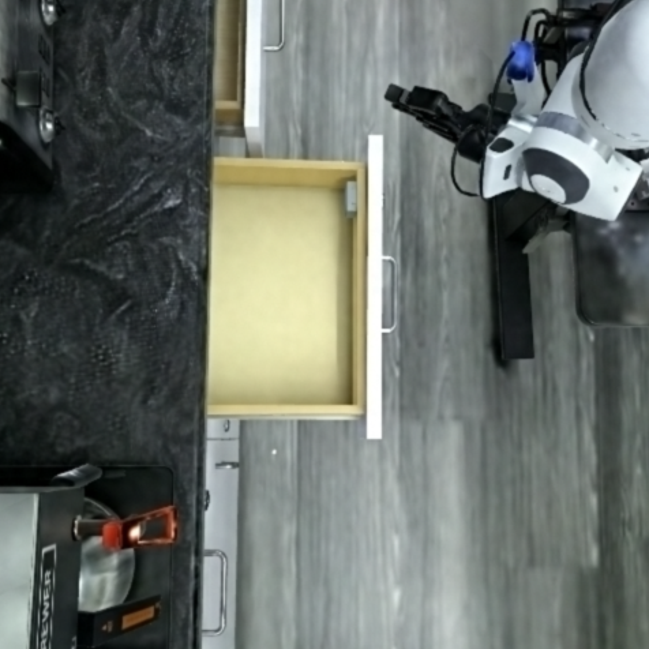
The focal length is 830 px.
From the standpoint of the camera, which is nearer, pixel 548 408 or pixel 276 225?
pixel 276 225

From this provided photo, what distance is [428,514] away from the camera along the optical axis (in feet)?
6.026

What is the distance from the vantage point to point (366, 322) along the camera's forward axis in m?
1.073

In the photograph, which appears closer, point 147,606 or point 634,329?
point 147,606

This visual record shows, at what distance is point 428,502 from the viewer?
72.45 inches

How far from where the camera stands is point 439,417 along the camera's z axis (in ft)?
6.125

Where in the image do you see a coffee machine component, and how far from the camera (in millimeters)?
(89, 634), 632 millimeters

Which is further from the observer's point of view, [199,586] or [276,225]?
[276,225]

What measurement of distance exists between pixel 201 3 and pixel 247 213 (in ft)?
0.907

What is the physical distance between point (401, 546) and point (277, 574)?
280mm

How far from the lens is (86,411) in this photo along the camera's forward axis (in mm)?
978

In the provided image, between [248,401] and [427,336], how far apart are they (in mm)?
830

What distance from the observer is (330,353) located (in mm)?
1151

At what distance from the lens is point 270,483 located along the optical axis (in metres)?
1.837

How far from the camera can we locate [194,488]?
0.970 m

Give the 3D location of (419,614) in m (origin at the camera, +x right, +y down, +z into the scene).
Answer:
(0.211, 0.644, 1.807)

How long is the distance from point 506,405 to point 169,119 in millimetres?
1129

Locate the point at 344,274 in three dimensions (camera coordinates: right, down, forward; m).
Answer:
(0.029, -0.070, 1.167)
